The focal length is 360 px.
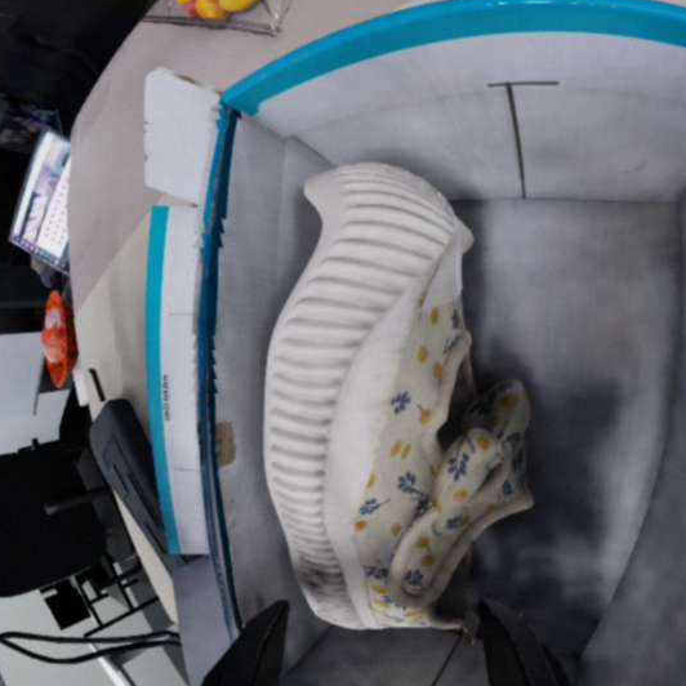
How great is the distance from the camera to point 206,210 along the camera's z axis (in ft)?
0.275

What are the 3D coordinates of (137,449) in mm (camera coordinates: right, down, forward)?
(-174, 87, 262)

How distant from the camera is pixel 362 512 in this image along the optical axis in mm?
83

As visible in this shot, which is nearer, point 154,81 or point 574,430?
point 154,81

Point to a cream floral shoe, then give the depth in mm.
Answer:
(375,468), 80 mm

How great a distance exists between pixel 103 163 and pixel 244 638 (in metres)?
0.475

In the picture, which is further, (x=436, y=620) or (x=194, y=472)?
(x=194, y=472)

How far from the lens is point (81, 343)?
0.364m

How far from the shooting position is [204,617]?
0.531ft

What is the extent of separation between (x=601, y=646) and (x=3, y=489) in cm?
142.4

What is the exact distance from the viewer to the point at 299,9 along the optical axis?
0.181m

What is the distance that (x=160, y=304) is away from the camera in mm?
207

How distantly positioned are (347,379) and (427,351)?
21mm

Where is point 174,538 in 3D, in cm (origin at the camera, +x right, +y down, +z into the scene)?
(-12.2, 13.8, 21.4)

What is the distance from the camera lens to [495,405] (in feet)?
0.377

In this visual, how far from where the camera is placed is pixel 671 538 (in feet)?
0.236

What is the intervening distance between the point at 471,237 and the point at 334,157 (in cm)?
5.7
